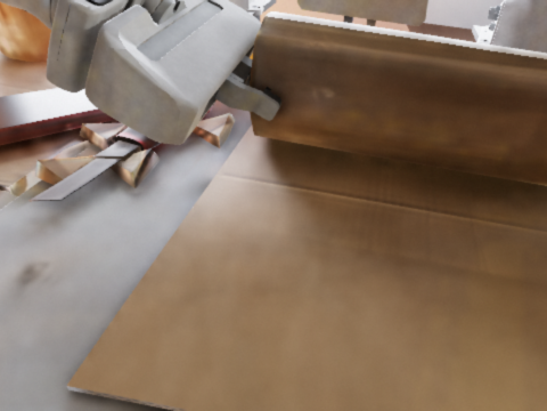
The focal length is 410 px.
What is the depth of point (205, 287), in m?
0.261
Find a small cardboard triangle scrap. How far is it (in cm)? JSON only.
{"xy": [211, 127], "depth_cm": 42.0}
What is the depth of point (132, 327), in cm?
23.4
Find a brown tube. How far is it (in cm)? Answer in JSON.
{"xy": [512, 91], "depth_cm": 32.7}
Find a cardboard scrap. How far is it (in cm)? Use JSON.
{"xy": [130, 168], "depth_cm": 34.5}
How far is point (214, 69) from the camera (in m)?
0.299
